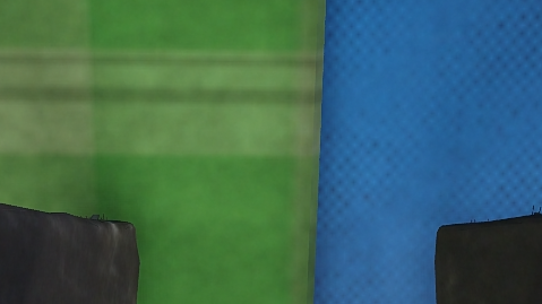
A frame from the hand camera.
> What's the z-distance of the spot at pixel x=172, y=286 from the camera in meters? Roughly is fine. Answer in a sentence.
The spot at pixel x=172, y=286 lies at roughly 0.11 m from the camera.
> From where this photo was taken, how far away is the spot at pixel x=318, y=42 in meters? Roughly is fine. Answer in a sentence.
The image puts the spot at pixel x=318, y=42 at a depth of 0.10 m.
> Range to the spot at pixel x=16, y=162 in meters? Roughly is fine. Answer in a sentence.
In this image, the depth of the spot at pixel x=16, y=162 is roughly 0.10 m.
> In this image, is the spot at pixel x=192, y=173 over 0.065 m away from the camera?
Yes
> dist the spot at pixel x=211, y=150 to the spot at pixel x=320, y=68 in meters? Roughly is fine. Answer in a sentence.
As the crow flies, the spot at pixel x=211, y=150 to the spot at pixel x=320, y=68 is 0.02 m.
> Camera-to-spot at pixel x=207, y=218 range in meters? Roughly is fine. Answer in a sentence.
The camera sees the spot at pixel x=207, y=218 at a depth of 0.11 m.
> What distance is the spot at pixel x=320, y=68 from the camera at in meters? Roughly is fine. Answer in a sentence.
From the viewpoint of this photo, the spot at pixel x=320, y=68 is 0.10 m away.
